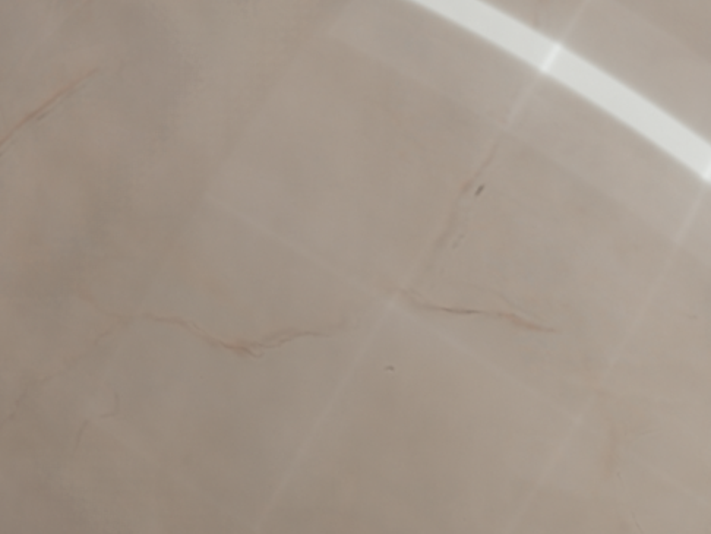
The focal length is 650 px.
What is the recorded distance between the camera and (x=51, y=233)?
18.9 cm

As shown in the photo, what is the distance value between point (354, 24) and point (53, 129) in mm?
100

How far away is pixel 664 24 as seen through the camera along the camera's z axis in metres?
0.182

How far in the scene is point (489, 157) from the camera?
0.180m

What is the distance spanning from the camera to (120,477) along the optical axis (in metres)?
0.178

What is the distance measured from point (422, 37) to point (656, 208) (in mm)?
85

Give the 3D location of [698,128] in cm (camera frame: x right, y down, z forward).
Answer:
(10.3, -4.6, 17.7)

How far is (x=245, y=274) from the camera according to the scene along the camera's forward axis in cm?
18.2

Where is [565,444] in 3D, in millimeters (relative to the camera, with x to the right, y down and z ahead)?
(58, 48, 169)

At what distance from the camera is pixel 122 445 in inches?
7.03

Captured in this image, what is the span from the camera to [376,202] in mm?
181

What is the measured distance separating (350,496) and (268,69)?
12.6 cm

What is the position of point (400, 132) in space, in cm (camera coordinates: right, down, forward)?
(1.2, -3.9, 18.3)

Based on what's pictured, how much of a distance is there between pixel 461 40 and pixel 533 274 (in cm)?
7.3

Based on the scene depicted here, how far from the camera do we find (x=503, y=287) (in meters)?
0.176

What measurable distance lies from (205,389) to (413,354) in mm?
59

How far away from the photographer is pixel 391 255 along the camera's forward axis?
0.179m
